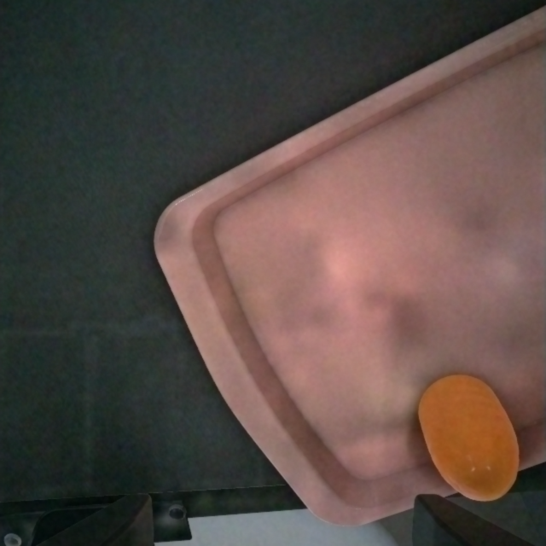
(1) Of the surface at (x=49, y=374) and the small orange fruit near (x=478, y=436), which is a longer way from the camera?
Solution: surface at (x=49, y=374)
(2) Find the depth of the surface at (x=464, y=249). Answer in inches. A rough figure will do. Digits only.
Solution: 9
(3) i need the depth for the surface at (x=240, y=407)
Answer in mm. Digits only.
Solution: 237
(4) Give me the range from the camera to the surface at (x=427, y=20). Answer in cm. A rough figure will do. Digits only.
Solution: 20
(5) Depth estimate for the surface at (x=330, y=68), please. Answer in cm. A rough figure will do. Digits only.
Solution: 21
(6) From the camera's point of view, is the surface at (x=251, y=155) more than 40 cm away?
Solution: nope
